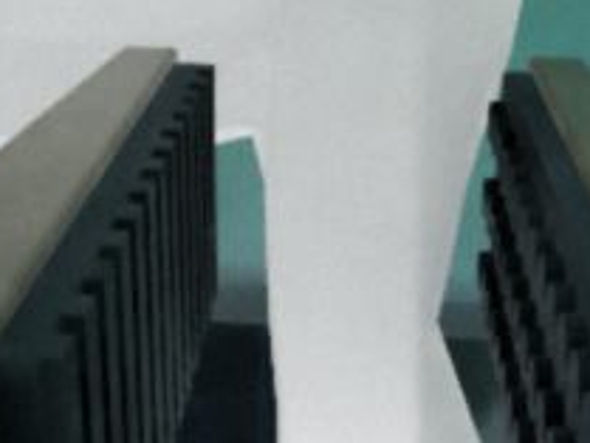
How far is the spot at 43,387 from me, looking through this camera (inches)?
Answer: around 2.0 inches
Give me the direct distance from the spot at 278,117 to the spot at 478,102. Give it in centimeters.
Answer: around 1.9 centimeters
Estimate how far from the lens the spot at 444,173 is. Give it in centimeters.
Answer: around 8.0 centimeters
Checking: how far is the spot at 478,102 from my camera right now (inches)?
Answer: around 3.5 inches
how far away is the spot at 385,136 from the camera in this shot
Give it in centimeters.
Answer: around 7.4 centimeters
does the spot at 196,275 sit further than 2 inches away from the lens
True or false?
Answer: true
